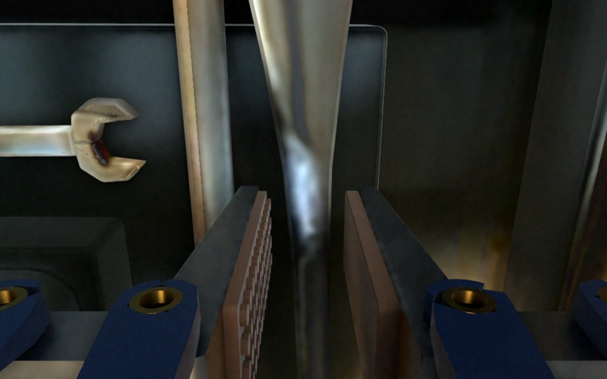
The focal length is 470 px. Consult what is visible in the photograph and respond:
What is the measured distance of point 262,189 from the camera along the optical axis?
149mm

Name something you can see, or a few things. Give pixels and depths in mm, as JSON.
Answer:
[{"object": "combination wrench", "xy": [89, 157], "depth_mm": 139}]

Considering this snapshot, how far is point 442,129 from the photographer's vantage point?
0.595 feet

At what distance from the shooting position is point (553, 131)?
128 millimetres

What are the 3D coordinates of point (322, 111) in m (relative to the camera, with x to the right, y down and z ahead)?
(0.004, -0.017, 0.105)

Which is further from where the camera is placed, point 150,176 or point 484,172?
point 484,172

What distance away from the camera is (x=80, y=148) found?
0.138 metres

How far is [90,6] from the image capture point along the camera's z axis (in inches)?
6.55

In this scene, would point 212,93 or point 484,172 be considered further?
point 484,172

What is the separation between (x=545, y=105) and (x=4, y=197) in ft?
0.546

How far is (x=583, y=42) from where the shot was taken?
0.114 meters

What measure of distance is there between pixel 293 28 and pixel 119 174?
73 mm

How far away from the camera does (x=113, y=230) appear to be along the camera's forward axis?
0.479 feet

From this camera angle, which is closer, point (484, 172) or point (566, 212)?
point (566, 212)

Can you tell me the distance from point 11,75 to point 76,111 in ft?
0.075

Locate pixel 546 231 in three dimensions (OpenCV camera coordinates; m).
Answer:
(0.067, 0.012, 0.131)

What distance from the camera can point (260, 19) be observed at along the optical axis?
96mm
